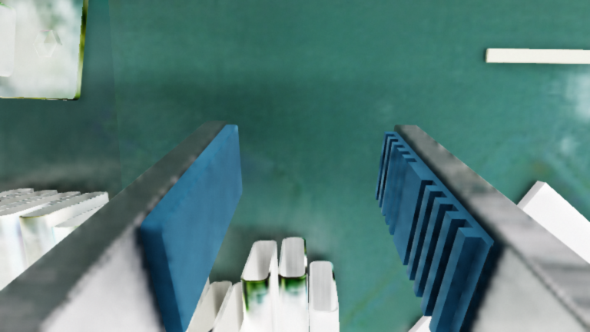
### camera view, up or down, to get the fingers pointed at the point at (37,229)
Down.

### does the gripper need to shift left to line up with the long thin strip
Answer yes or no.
No.

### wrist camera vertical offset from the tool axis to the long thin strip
Up by 23 millimetres.

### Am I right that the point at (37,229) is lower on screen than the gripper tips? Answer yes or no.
Yes.

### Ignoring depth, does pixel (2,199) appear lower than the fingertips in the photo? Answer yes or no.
Yes.

